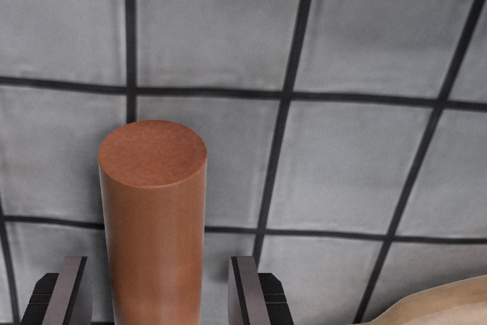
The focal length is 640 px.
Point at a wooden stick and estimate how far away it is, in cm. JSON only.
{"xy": [161, 207], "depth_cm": 14.5}
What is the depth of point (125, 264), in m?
0.161
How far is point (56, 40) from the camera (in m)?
0.147
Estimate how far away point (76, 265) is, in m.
0.181
